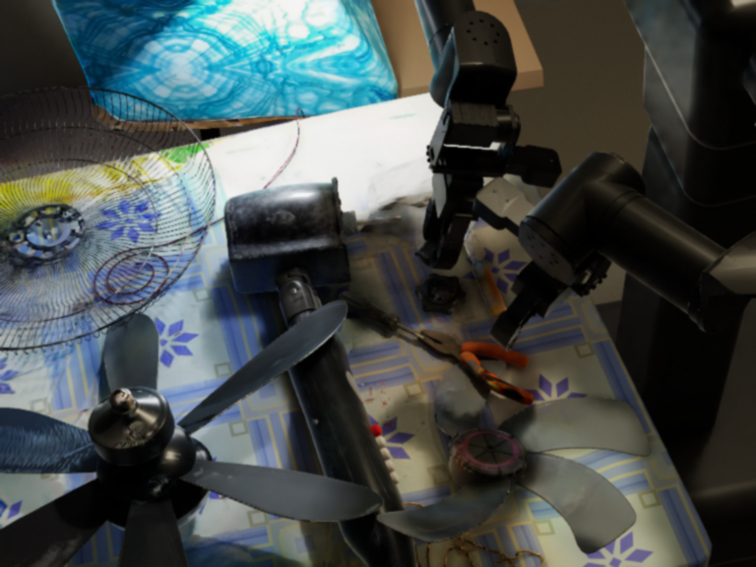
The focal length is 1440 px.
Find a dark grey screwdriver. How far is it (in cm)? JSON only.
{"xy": [364, 311], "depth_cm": 195.0}
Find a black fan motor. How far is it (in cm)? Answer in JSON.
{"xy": [303, 218], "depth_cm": 192.7}
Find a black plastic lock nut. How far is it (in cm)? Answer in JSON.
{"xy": [439, 306], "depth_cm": 196.2}
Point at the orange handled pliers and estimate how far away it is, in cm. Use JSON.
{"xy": [449, 346], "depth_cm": 191.5}
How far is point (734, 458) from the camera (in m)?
2.329
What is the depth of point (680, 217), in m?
1.961
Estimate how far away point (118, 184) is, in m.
2.147
